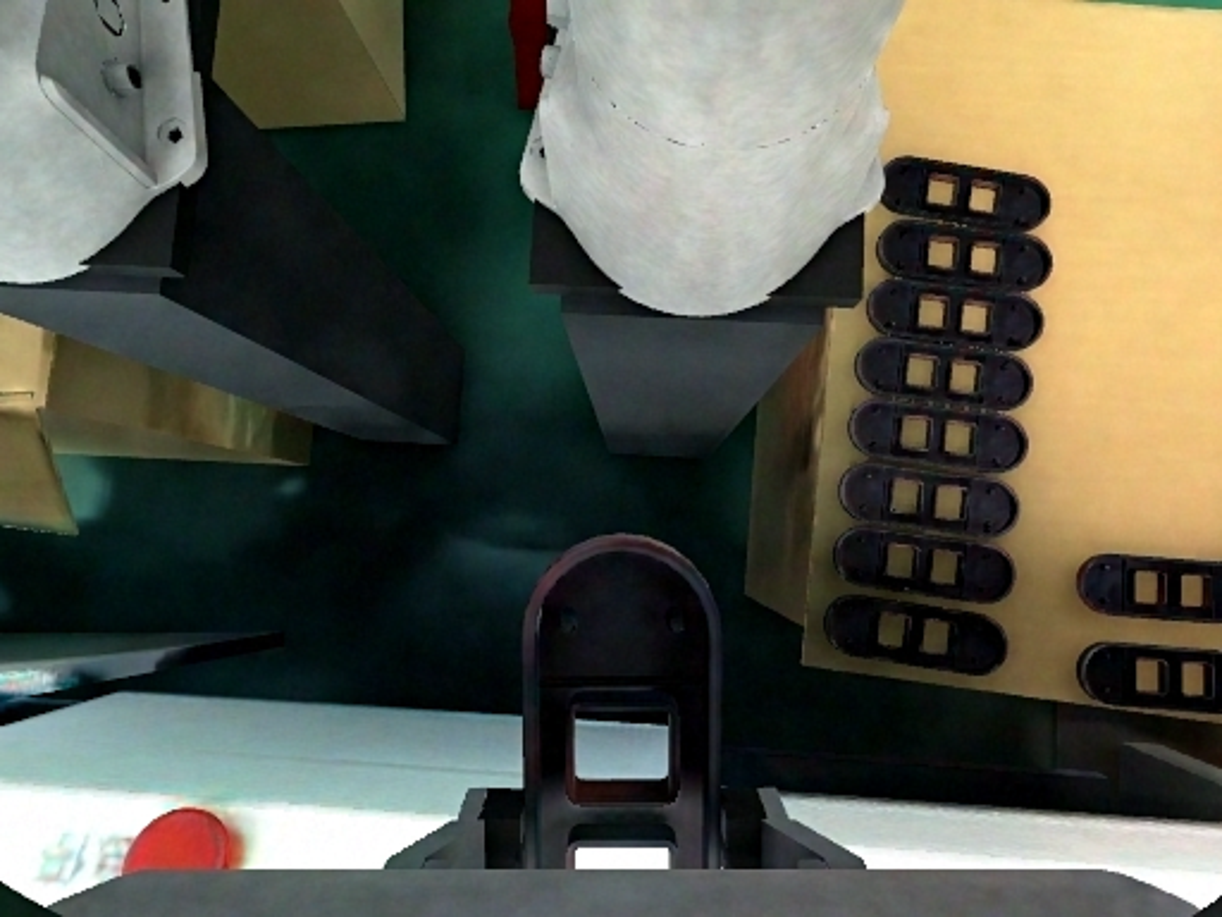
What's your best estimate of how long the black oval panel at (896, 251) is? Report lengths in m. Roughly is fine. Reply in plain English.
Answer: around 0.14 meters
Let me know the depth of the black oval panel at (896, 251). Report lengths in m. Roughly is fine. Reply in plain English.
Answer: Somewhere near 0.64 meters.
